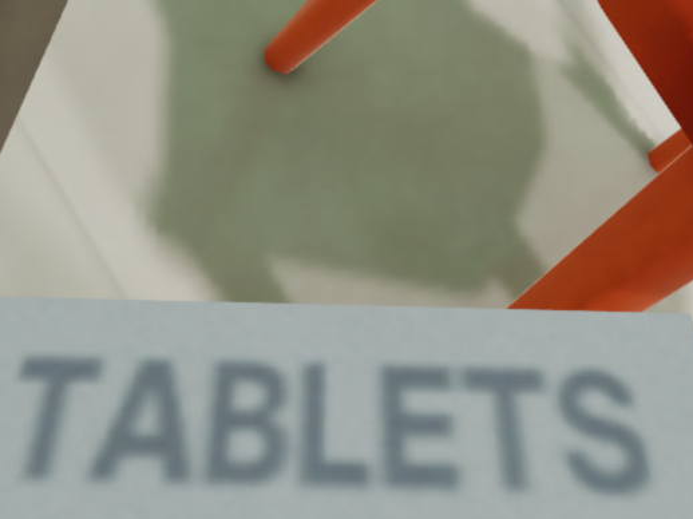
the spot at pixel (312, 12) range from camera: 79.2 cm
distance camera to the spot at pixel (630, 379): 9.3 cm
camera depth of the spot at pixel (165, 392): 9.1 cm
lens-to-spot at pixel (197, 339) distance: 9.5 cm
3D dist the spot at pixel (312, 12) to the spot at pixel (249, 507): 73.6 cm
